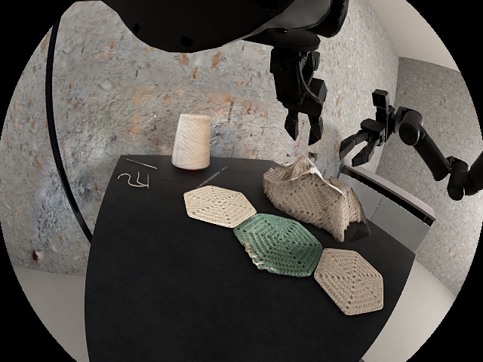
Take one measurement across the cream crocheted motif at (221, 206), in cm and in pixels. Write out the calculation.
Physical size ≈ 15.7 cm
Opposite edges: (184, 197), (253, 214)
Apparent size = √((253 - 184)² + (214 - 197)²) = 71 px
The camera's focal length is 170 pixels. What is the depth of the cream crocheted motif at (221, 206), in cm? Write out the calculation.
Distance from the camera = focal length · physical size / apparent size = 170 · 15.7 / 71 = 37.6 cm
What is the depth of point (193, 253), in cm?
23.0
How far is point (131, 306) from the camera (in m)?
0.12
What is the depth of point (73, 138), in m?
0.39
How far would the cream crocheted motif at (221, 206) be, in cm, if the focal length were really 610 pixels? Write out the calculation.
Distance from the camera = focal length · physical size / apparent size = 610 · 15.7 / 71 = 134.9 cm
